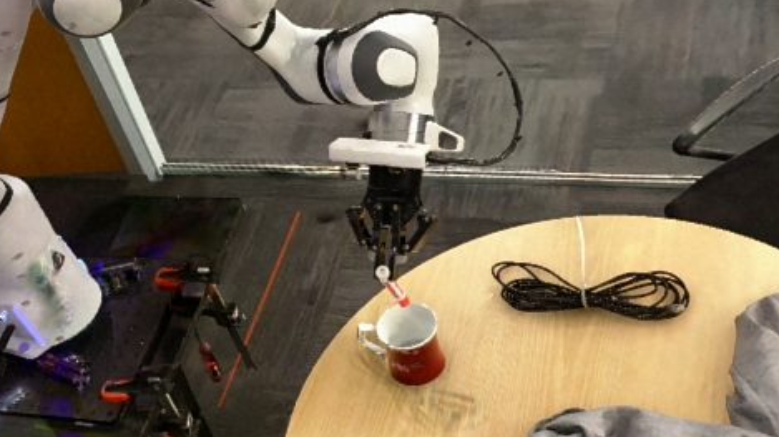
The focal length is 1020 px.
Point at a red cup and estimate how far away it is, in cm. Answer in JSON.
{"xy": [401, 339], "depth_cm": 162.0}
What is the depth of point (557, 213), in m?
2.795
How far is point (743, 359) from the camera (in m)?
1.438
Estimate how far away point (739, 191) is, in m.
2.011
